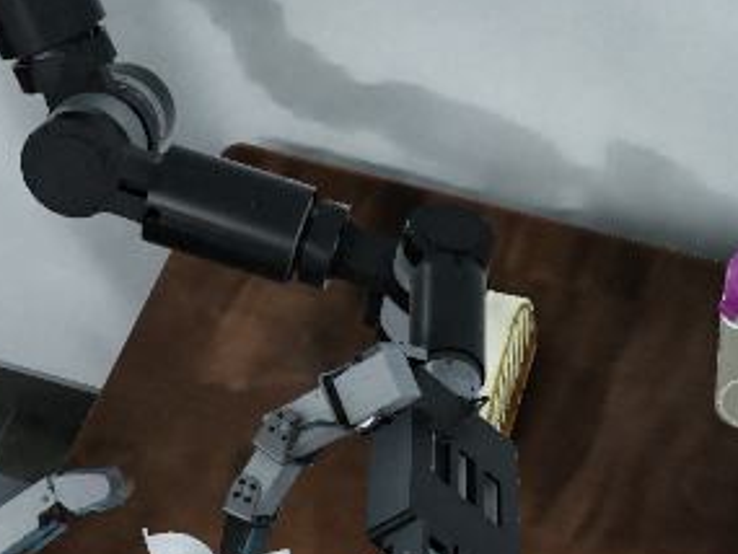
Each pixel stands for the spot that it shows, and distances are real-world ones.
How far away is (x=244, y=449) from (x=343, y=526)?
4.35 inches

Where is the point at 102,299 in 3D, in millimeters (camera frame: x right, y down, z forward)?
(-308, 25, 2202)

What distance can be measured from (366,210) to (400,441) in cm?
58.7

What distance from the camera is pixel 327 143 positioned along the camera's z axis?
5.703 feet

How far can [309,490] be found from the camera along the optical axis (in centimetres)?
153.1

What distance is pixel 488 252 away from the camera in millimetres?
1281

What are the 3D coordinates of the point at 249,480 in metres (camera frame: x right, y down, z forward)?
(-0.070, 0.120, 1.118)

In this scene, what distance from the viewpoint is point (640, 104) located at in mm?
1515

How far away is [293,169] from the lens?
5.587 ft

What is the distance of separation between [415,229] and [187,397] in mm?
381

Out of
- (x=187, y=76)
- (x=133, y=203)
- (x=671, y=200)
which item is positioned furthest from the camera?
(x=187, y=76)

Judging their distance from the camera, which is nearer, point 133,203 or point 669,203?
point 133,203

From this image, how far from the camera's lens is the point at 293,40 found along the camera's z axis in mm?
1617

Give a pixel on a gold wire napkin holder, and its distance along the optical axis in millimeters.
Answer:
[521, 374], 1551 millimeters

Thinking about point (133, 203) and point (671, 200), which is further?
point (671, 200)

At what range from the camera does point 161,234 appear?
4.299 feet

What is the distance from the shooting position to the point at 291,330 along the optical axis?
161.3 cm

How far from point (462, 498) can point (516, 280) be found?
525 millimetres
